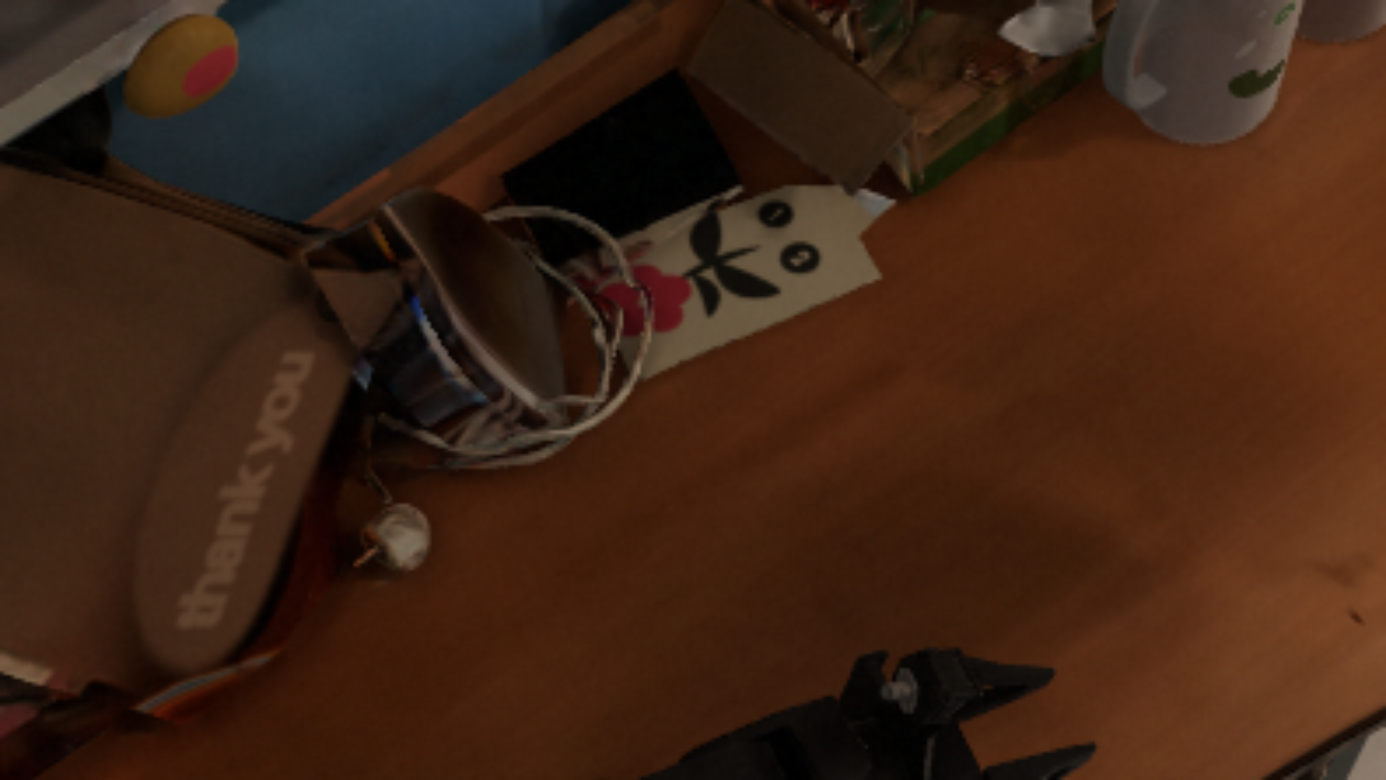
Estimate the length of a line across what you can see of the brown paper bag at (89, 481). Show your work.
Physical size ≈ 29.1 cm
Edges: (22, 678), (189, 192)
Size in pixels = √((189 - 22)² + (678 - 192)²) = 514 px
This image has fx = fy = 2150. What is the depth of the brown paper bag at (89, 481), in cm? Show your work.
Depth = focal length · physical size / size in pixels = 2150 · 29.1 / 514 = 121.7 cm
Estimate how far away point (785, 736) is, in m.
1.007
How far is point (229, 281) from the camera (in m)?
1.153
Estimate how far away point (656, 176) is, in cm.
137.9
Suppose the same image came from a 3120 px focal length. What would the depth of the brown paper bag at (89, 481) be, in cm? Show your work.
Depth = focal length · physical size / size in pixels = 3120 · 29.1 / 514 = 176.6 cm
